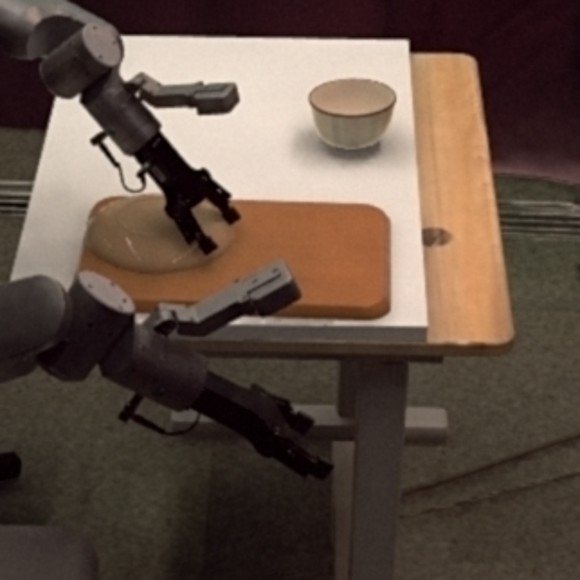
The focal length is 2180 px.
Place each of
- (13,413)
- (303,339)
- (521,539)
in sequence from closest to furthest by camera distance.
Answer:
(303,339) < (521,539) < (13,413)

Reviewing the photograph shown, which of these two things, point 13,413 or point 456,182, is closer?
point 456,182

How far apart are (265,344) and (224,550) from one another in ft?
2.48

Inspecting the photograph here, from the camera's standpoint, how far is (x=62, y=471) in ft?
11.01

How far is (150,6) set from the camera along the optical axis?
4.21m

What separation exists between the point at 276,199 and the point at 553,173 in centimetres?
153.9

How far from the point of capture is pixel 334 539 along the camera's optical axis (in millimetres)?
3170

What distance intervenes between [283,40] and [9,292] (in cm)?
136.4

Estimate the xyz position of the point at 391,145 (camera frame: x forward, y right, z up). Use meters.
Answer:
(2.893, 0.135, 0.192)

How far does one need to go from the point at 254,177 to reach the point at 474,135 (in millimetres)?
338

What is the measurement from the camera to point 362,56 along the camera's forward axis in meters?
3.13

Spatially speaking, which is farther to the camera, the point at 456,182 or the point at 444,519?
the point at 444,519

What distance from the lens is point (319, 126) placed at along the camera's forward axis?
2854 millimetres

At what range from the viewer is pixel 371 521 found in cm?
267.8

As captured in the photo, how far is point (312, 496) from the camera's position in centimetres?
331.6

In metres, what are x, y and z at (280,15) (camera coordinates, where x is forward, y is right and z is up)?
(4.141, -0.019, 0.520)

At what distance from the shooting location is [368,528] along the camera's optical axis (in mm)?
2684

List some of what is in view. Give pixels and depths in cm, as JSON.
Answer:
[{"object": "bowl", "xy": [355, 116], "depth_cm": 281.8}]
